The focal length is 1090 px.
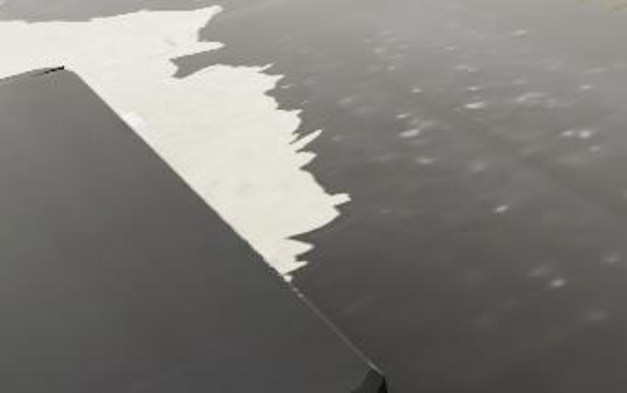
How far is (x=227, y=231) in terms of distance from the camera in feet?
0.695

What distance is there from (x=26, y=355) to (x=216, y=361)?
0.118 feet

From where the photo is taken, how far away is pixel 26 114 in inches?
12.72

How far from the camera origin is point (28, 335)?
18.7 cm

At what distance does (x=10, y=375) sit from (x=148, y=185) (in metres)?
0.077

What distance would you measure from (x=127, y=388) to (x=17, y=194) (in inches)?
4.20

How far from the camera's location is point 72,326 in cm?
18.6

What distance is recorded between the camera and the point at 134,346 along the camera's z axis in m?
0.175

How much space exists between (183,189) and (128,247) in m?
0.029

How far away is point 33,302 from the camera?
199mm

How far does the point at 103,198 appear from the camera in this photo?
0.795 feet

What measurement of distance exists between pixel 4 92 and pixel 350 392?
0.778 feet

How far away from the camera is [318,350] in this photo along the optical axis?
0.162 meters

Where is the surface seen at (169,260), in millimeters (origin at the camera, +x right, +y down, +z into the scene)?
(-27, 12, 203)

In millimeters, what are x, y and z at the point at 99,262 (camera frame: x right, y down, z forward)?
(-41, 13, 210)

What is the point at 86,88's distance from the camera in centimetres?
33.9

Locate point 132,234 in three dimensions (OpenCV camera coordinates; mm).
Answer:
(-36, 8, 219)
